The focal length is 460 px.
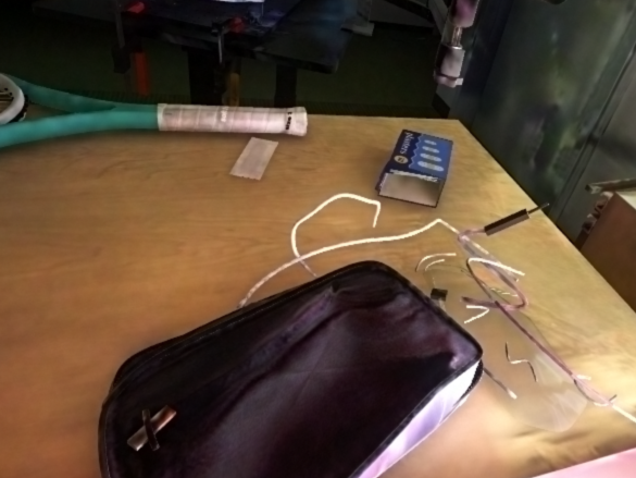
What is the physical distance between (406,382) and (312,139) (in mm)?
414

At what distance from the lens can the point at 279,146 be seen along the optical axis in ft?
2.01

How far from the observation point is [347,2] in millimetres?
1279

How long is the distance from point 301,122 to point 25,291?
0.36 meters

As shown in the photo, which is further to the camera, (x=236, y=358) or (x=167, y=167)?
(x=167, y=167)

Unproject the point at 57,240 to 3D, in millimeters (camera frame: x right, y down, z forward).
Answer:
(-227, -1, 443)

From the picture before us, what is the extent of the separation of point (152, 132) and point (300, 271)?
30.1 cm

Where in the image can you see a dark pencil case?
(301, 378)

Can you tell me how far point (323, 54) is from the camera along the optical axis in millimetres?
915

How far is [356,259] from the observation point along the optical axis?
45.8 cm

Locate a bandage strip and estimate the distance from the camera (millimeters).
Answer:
(259, 157), 582 millimeters

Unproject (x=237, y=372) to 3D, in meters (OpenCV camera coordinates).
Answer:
(-0.047, 0.082, 0.299)

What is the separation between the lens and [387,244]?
481 mm

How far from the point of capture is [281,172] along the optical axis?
0.56m

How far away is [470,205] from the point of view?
1.818ft

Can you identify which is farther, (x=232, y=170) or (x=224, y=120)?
(x=224, y=120)

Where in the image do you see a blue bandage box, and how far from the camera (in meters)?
(425, 181), 0.581 meters

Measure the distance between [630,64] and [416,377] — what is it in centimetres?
154.1

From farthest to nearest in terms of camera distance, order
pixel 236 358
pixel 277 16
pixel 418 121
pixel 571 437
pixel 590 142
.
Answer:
pixel 590 142
pixel 277 16
pixel 418 121
pixel 571 437
pixel 236 358

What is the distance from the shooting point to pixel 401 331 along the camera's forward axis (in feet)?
1.09
